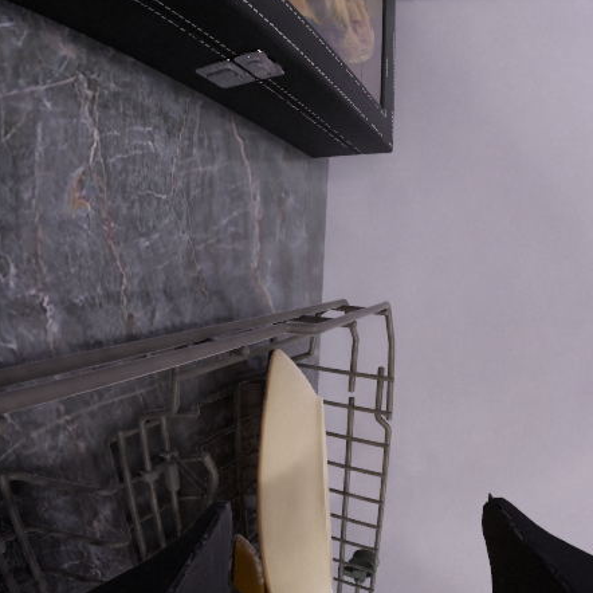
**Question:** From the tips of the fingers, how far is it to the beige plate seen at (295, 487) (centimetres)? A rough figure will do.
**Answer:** ~6 centimetres

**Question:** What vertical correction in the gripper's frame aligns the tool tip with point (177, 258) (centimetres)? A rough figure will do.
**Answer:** up: 11 centimetres

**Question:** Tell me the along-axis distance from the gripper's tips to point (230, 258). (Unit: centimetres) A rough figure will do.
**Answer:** ~15 centimetres

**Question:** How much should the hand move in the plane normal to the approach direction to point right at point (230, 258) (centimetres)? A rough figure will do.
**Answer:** left: 8 centimetres; up: 11 centimetres

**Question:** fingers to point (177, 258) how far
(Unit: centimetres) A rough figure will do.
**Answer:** ~18 centimetres

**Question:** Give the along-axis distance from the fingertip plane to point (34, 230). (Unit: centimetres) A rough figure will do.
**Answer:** ~2 centimetres

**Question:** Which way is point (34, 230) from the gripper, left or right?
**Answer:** left

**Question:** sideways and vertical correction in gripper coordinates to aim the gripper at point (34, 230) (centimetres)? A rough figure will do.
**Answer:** left: 14 centimetres; up: 11 centimetres

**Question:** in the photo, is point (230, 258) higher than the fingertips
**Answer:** yes

